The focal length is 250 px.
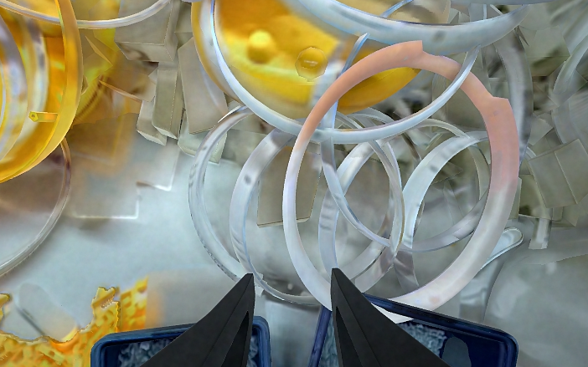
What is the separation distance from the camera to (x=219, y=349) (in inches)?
2.58

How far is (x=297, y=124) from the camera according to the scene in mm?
154

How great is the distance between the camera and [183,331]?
0.179 m

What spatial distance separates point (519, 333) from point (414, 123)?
21.8cm

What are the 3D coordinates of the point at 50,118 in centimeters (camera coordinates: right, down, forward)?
(-16.1, -4.3, 16.9)

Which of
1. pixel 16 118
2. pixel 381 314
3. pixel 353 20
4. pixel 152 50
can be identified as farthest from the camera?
pixel 152 50

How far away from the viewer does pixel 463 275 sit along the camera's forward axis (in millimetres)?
200

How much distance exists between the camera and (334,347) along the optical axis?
0.727 ft

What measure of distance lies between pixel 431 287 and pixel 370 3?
8.13 inches

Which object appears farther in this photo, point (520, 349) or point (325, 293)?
point (520, 349)

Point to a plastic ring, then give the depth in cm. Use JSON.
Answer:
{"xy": [502, 180], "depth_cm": 19.8}

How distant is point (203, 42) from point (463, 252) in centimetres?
25.4

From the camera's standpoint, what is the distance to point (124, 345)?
0.190 meters

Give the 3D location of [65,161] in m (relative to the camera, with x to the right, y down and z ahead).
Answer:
(-0.232, -0.022, 0.259)

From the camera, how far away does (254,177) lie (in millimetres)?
167

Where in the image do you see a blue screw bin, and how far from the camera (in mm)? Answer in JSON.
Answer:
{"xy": [501, 361], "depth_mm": 185}

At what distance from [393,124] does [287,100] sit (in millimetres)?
66

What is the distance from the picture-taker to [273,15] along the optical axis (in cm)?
16.6
